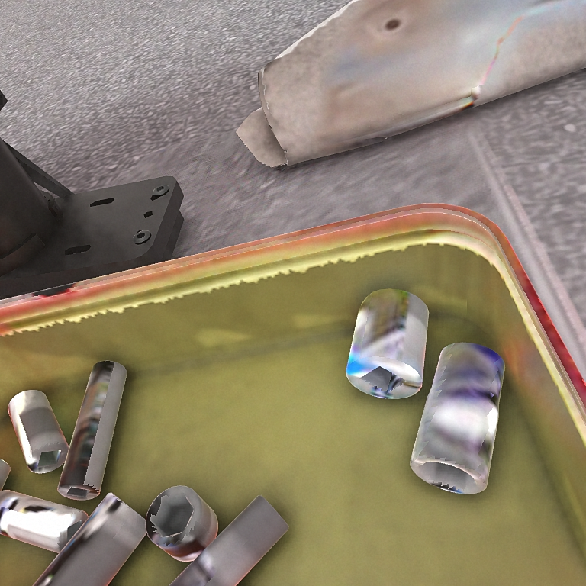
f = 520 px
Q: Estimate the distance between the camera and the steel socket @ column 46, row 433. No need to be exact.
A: 20 cm.
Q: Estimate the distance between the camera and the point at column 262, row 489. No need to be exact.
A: 18 cm.
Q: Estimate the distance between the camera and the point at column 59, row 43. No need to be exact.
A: 67 cm.
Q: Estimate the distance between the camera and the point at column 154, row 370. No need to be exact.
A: 23 cm.
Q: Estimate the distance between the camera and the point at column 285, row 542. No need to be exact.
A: 16 cm.
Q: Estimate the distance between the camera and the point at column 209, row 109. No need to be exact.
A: 41 cm.
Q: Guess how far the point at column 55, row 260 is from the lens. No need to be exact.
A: 26 cm.
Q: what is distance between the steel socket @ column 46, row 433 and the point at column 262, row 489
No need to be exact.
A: 9 cm.
